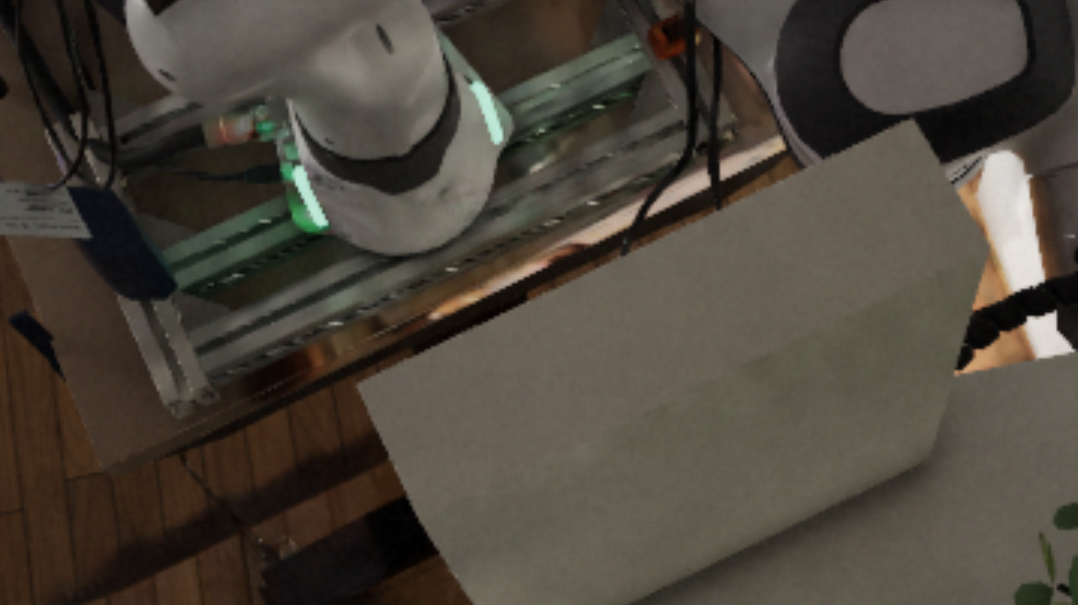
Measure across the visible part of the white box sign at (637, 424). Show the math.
True size: about 14.6 cm
Edge pixels: (424, 527), (987, 256)
Size in the image = sqrt((987 - 424)^2 + (527 - 256)^2) = 625 px
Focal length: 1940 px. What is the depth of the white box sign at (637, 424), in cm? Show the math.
Distance = focal length * true size / size in the image = 1940 * 14.6 / 625 = 45.3 cm
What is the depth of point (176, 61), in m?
1.163
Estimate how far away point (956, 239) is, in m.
0.451
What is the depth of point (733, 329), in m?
0.451
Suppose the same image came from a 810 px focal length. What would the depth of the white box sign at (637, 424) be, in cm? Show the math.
Distance = focal length * true size / size in the image = 810 * 14.6 / 625 = 18.9 cm
